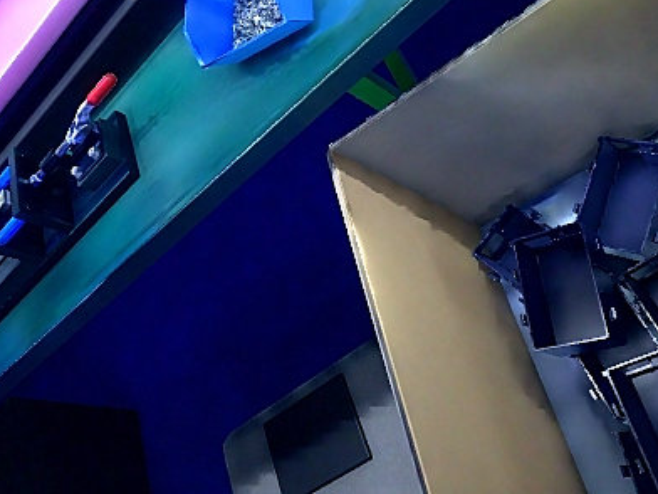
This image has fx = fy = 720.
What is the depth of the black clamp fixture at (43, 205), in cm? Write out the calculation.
True size ~ 11.9 cm
Edge pixels: (6, 169), (79, 239)
Size in the image = sqrt((79 - 6)**2 + (239 - 169)**2) = 101 px
Depth = focal length * true size / size in the image = 720 * 11.9 / 101 = 84.8 cm
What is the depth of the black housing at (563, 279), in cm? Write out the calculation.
True size ~ 13.2 cm
Edge pixels: (553, 228), (578, 354)
Size in the image = sqrt((578 - 553)**2 + (354 - 228)**2) = 128 px
Depth = focal length * true size / size in the image = 720 * 13.2 / 128 = 74.2 cm
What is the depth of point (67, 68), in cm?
88.6
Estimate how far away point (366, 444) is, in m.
1.159
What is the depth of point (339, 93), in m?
0.674
